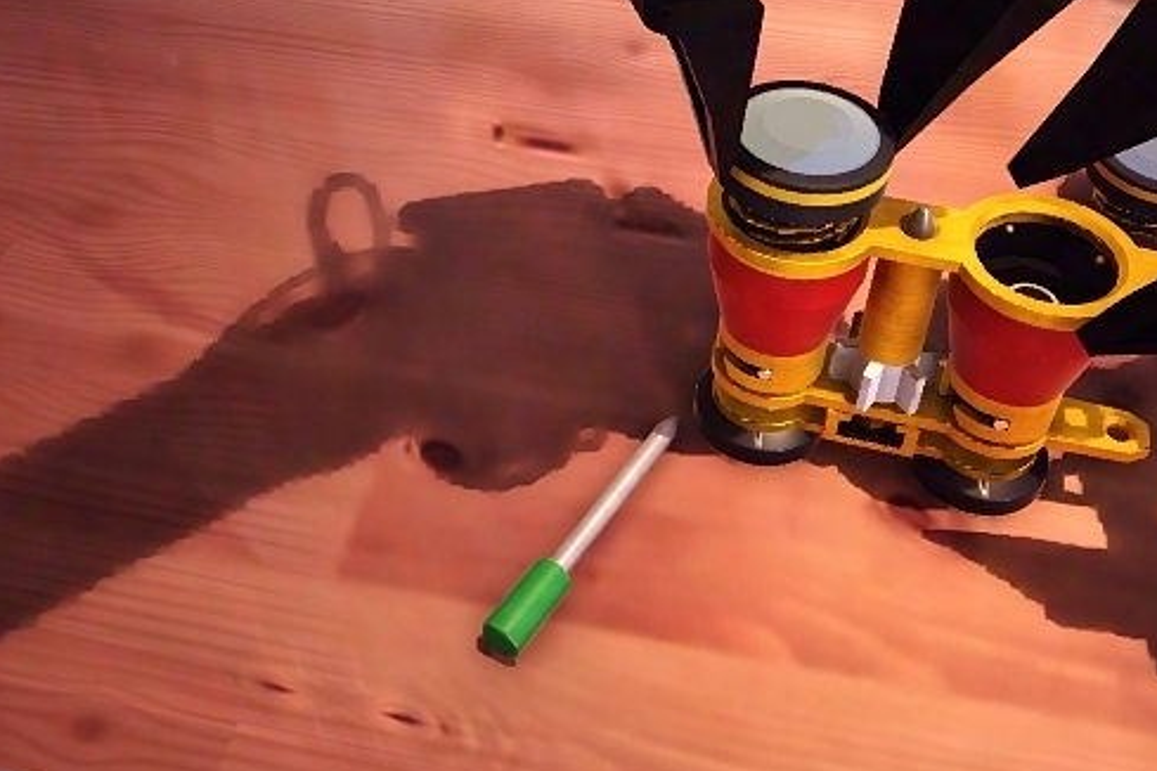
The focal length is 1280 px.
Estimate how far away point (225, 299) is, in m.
0.497
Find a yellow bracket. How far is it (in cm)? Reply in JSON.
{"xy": [1070, 419], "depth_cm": 41.4}
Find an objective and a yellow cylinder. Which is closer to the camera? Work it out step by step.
Objective: pixel (848, 157), depth ≈ 36.2 cm
Yellow cylinder: pixel (881, 334), depth ≈ 40.1 cm
Compare the depths: 36.2 < 40.1
Answer: objective
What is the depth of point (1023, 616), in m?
0.395
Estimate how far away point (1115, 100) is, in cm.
38.7
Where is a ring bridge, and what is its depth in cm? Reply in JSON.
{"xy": [949, 254], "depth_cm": 37.4}
